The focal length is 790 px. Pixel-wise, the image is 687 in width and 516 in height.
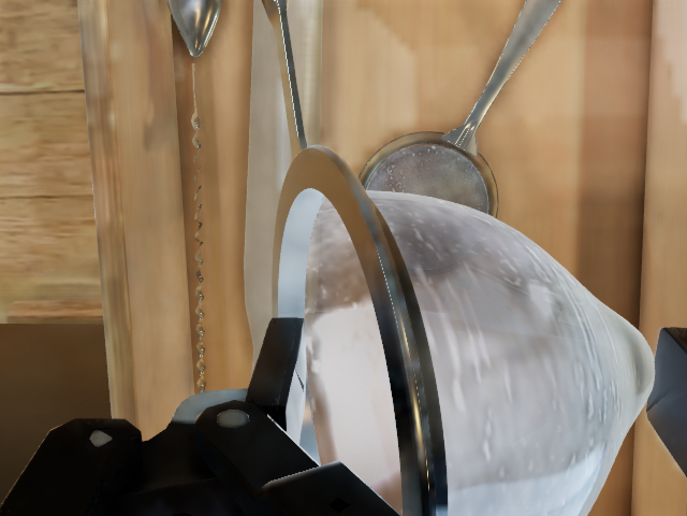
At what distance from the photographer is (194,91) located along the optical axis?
0.412m

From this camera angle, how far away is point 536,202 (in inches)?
16.16

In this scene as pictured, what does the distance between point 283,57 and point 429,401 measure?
0.091m

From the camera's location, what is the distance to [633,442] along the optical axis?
0.429 meters

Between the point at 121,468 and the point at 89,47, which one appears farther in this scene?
the point at 89,47

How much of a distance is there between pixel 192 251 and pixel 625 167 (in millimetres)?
233

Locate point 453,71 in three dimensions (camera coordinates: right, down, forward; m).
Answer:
(0.056, -0.095, 0.402)

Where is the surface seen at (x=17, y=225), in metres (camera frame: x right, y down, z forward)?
(-0.443, -0.045, 1.073)

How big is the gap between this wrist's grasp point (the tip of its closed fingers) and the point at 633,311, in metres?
0.273

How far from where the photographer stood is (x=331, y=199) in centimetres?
13.4

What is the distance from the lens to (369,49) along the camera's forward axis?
0.404 m

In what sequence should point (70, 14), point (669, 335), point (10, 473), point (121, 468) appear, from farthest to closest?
point (70, 14) > point (10, 473) > point (669, 335) > point (121, 468)

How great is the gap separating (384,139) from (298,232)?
0.243 m

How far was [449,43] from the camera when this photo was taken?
0.400 meters

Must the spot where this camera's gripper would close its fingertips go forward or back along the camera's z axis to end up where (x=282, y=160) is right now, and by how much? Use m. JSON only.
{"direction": "forward", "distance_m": 0.207}

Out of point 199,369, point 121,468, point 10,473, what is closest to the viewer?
point 121,468

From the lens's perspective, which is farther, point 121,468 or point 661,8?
point 661,8

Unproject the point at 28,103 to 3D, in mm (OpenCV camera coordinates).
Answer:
(-416, -203, 1040)

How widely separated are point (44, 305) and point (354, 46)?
2.704 feet

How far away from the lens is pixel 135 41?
1.173 ft

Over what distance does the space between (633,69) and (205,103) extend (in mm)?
220

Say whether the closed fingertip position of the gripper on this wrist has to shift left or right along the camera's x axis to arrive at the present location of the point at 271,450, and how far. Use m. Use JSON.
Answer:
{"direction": "left", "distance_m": 0.039}

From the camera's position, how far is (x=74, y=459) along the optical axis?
4.26 inches

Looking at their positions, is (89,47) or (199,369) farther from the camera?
(199,369)

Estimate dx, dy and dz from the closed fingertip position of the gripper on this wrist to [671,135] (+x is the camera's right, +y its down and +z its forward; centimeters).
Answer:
(12.1, -7.5, 18.6)

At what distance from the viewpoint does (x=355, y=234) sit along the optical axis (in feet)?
0.398

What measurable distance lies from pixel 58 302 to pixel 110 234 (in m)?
0.808
